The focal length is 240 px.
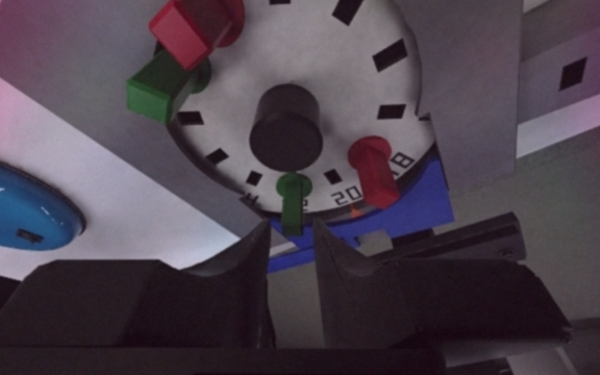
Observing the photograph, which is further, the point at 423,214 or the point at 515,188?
the point at 515,188

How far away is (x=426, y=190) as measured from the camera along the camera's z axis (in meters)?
0.157

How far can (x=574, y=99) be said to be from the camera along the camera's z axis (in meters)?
0.123

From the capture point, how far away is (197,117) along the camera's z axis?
0.138 metres

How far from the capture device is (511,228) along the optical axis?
260 mm

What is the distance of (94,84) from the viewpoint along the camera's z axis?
10.9 centimetres

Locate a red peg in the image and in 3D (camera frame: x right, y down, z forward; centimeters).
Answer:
(193, 11), at (-3.1, -5.0, 7.0)

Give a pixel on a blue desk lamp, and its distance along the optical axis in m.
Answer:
(22, 200), 0.205 m

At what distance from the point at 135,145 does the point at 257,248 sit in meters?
0.092

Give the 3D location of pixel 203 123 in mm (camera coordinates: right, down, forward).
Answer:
(-54, -35, 134)

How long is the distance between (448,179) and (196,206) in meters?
0.169

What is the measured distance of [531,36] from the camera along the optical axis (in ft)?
0.377

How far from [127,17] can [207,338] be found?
0.372ft

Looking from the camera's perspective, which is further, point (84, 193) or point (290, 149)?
point (84, 193)

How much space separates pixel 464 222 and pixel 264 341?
60.74 inches

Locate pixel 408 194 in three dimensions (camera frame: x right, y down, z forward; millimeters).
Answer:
(71, 5, 160)

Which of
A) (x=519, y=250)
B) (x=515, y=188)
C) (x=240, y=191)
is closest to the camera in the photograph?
(x=240, y=191)

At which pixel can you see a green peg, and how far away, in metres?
(297, 182), 0.161 metres

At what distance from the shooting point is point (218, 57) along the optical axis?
10.9 cm

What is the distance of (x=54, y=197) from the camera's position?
0.737 ft
